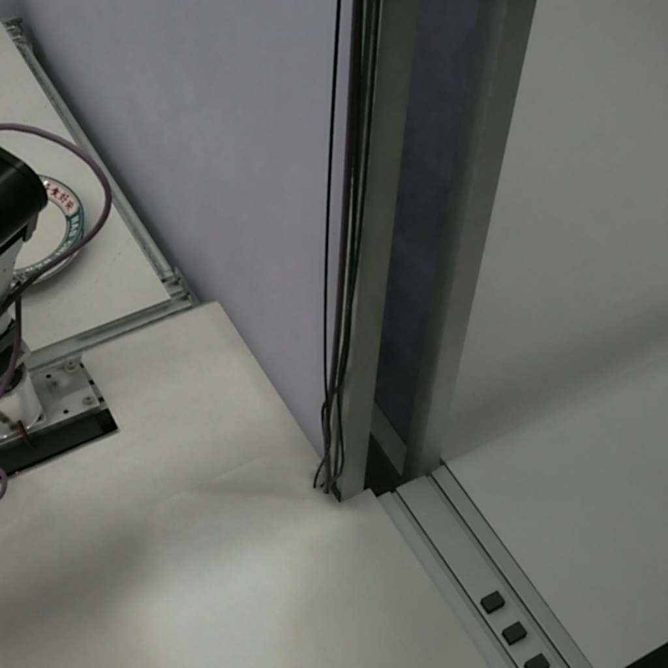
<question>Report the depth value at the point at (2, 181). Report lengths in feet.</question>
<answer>3.1</answer>
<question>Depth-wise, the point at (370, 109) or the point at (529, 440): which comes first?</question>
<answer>point at (370, 109)</answer>
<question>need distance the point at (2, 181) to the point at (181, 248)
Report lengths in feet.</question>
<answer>1.8</answer>
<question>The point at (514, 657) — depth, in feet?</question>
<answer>3.6</answer>
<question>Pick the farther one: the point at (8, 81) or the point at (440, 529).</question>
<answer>point at (8, 81)</answer>
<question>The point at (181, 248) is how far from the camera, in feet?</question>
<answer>4.8</answer>
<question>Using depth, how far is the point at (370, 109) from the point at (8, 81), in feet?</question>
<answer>3.6</answer>
